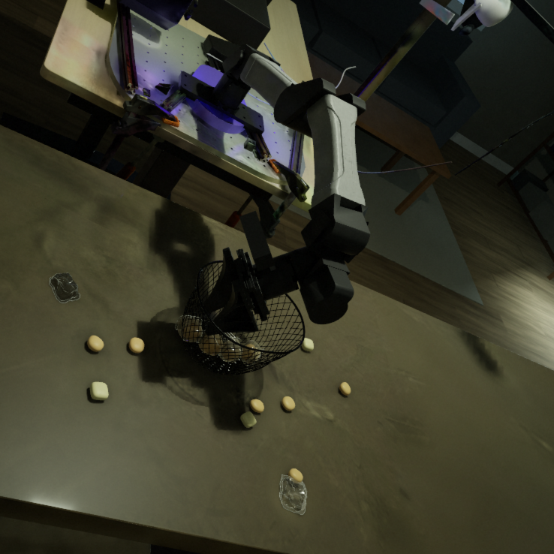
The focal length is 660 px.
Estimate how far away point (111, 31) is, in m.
1.377
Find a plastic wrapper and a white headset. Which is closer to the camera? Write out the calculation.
Plastic wrapper: at (66, 291), depth ≈ 94.2 cm
White headset: at (483, 5), depth ≈ 136.4 cm
Comparison: 94.2 < 136.4
Closer: plastic wrapper
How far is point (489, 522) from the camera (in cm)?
117.9
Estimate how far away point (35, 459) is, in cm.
76.9
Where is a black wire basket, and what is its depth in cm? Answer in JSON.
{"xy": [292, 302], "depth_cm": 107.8}
